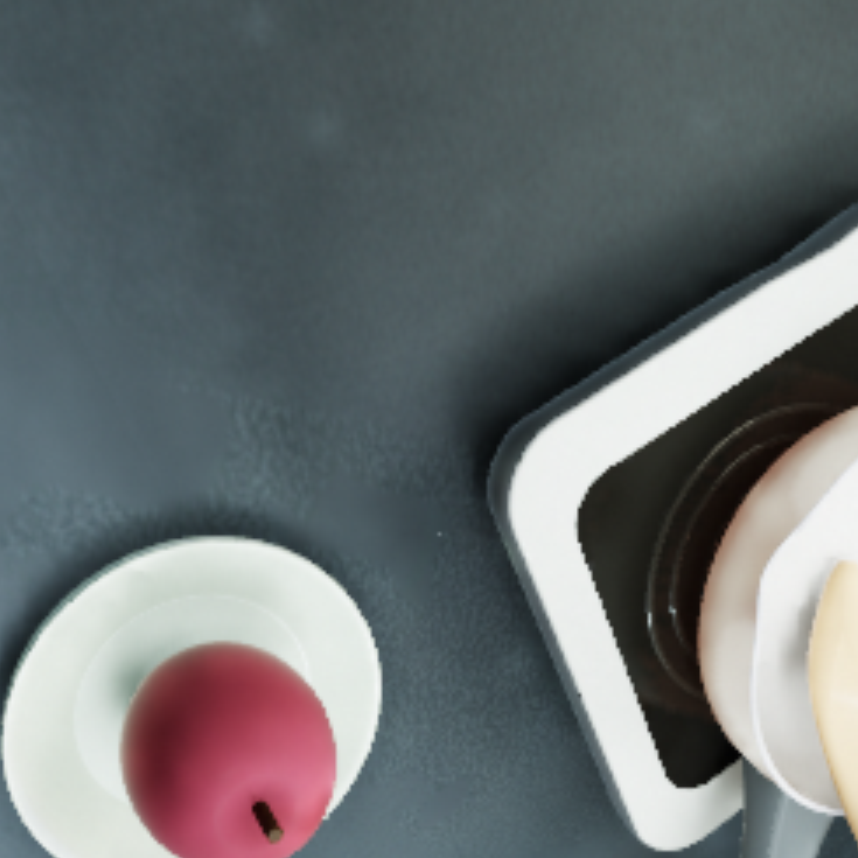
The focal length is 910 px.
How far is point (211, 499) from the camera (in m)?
0.23
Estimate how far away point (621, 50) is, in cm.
23.3
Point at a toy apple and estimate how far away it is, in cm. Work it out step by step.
Location: (229, 758)
Edge pixels: (119, 756), (336, 756)
Size in the image = 336 - 119 = 217 px
Actual size: about 4.8 cm
Depth = focal length * actual size / size in the image = 910 * 4.8 / 217 = 20.1 cm
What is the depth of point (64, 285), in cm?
20.2
